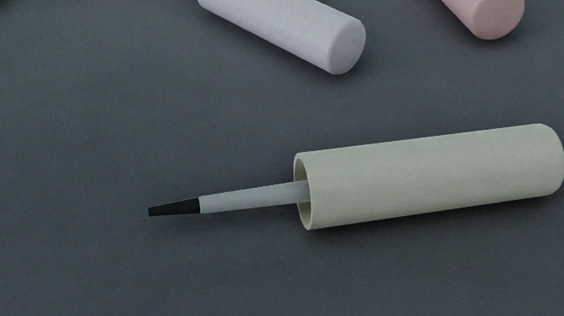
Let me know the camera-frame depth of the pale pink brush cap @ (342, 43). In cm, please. Roughly 18.9 cm.
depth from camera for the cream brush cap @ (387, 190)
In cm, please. Roughly 14.0 cm.
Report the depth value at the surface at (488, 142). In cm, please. Roughly 14.7 cm.
